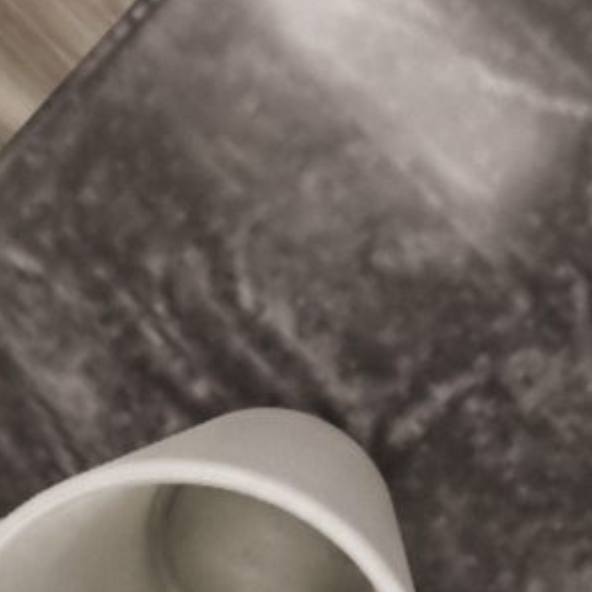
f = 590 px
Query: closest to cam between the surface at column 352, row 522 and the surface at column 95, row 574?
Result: The surface at column 352, row 522.
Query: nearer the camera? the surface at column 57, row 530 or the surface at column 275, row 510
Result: The surface at column 57, row 530.
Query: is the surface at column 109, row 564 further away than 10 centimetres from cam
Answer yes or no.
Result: Yes.
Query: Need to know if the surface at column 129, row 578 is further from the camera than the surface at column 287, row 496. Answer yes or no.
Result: Yes.
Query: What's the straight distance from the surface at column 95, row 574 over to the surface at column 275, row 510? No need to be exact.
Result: About 5 centimetres.
